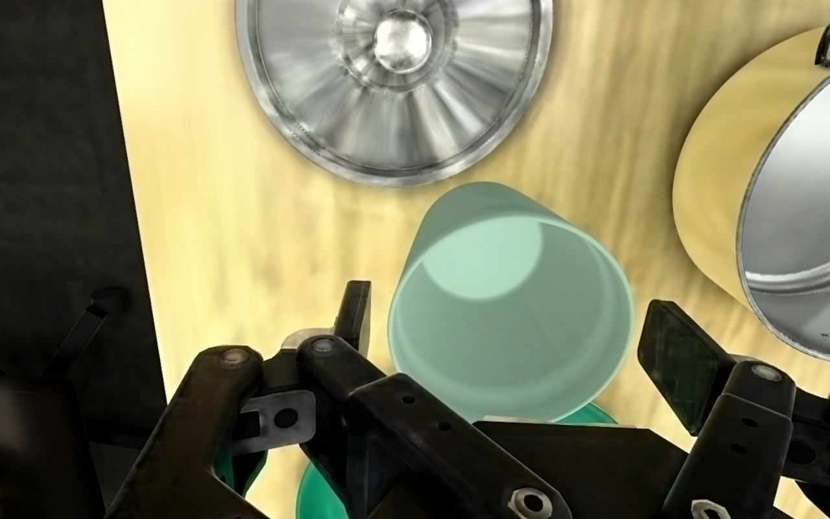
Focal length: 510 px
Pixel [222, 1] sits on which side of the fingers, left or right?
left
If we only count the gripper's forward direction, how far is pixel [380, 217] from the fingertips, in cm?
6 cm
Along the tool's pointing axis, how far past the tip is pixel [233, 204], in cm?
6 cm
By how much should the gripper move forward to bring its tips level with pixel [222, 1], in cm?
6 cm
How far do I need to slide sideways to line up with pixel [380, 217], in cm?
left by 5 cm
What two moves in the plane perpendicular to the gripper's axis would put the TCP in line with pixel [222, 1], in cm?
left by 10 cm / up by 10 cm
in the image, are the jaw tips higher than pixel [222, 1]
no
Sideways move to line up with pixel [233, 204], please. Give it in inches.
left by 4 in
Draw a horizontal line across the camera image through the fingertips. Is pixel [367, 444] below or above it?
below
